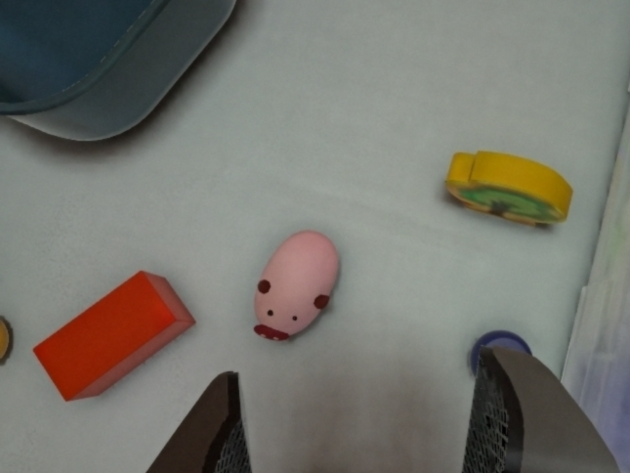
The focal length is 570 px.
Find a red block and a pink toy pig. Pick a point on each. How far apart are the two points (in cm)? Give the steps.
Red block: pixel (136, 324), depth ≈ 25.8 cm
Pink toy pig: pixel (284, 302), depth ≈ 25.9 cm
Difference across the image ≈ 6.8 cm
Depth difference = 25.9 - 25.8 = 0.1 cm
Straight-line distance = √(difference across the image² + depth difference²) = √(6.8² + 0.1²) = 6.8 cm
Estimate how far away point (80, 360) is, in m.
0.255
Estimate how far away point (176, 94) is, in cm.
30.9
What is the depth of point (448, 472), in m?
0.274
